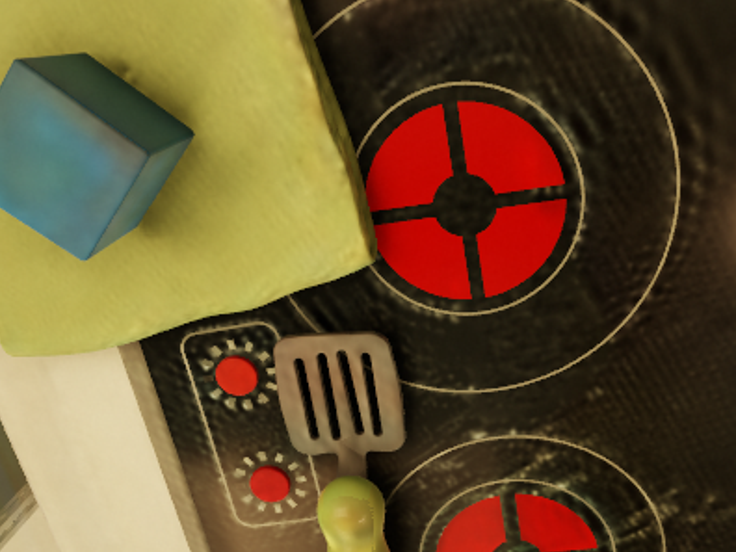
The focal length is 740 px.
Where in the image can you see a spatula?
(367, 551)

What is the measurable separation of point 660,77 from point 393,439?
0.119 metres

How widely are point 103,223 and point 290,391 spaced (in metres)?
0.070

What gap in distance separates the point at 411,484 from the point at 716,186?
11.9 centimetres

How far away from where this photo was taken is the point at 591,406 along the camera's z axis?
7.90 inches

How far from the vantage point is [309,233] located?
7.31 inches

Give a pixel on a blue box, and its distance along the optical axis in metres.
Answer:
(69, 184), 0.160 metres

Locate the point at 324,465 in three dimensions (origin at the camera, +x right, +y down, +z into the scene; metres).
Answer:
(-0.013, 0.057, 0.220)

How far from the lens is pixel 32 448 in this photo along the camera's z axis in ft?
0.779

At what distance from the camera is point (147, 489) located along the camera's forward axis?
0.777 ft

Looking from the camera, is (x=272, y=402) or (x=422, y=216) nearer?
(x=422, y=216)

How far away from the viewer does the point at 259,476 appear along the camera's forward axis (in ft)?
0.726

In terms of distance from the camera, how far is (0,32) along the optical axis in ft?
0.590

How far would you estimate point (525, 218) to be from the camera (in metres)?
0.186

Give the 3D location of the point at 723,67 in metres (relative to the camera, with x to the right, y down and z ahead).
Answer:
(0.083, -0.049, 0.167)

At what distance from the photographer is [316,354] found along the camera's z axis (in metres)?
0.199

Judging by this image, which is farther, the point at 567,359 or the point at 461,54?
the point at 567,359

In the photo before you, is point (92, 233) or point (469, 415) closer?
point (92, 233)

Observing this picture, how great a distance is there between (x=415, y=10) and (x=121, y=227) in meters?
0.084
